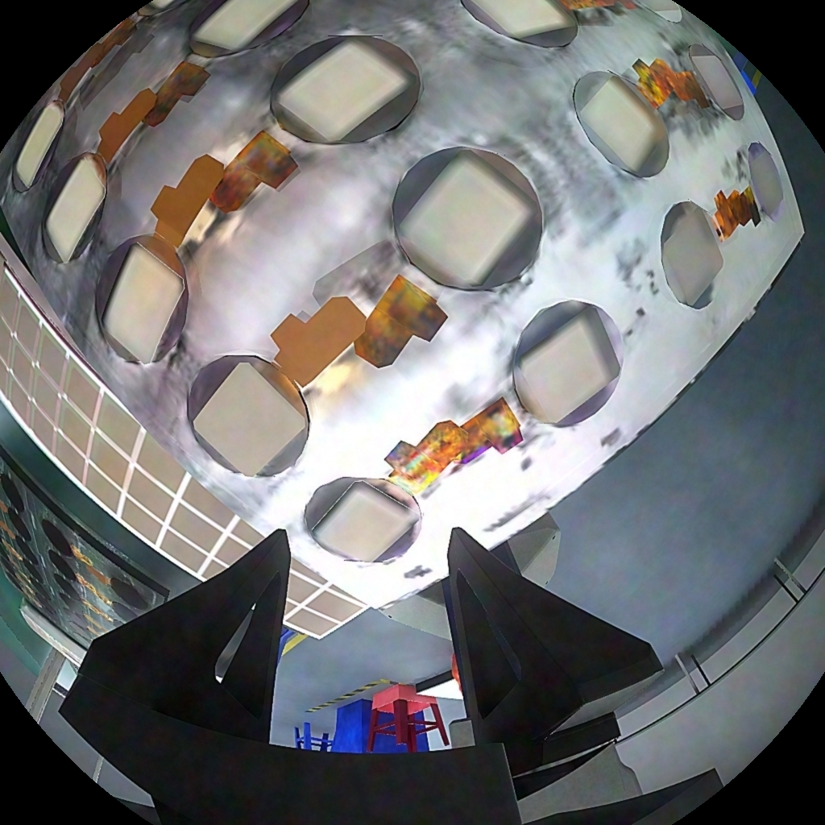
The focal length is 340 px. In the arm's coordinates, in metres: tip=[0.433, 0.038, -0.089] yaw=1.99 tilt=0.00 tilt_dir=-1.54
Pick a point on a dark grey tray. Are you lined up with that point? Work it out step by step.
Dark grey tray: at (53, 511)
Spot straight below the gripper: (368, 529)
Offset right in the image ≈ -0.271 m
Offset up in the image ≈ -0.072 m, ignoring height (the point only appears above the landing spot because of the viewpoint)
Image right, in the arm's axes = (cos(yaw), sin(yaw)) = (cos(1.99), sin(1.99)) = (-0.407, 0.913)
Image up, in the arm's axes = (-sin(yaw), cos(yaw)) = (-0.913, -0.407)
Move = offset right · image right + offset up · image up = -0.271 · (-0.407, 0.913) + (-0.072) · (-0.913, -0.407) = (0.176, -0.218) m
Goal = tip + move = (0.433, 0.038) + (0.176, -0.218) = (0.609, -0.180) m
Length of the move = √(0.176² + (-0.218)²) = 0.280 m
Lined up (within 0.02 m)? 0.280 ≥ 0.02, so no
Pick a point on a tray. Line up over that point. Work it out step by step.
Tray: at (536, 206)
Spot straight below the gripper: (368, 529)
Offset right in the image ≈ 0.042 m
Offset up in the image ≈ 0.108 m
Image right, in the arm's axes = (cos(yaw), sin(yaw)) = (cos(1.99), sin(1.99)) = (-0.407, 0.913)
Image up, in the arm's axes = (-sin(yaw), cos(yaw)) = (-0.913, -0.407)
Move = offset right · image right + offset up · image up = 0.042 · (-0.407, 0.913) + 0.108 · (-0.913, -0.407) = (-0.116, -0.006) m
Goal = tip + move = (0.433, 0.038) + (-0.116, -0.006) = (0.317, 0.032) m
Length of the move = √((-0.116)² + (-0.006)²) = 0.116 m
Lined up already (within 0.02 m)? 0.116 ≥ 0.02, so no
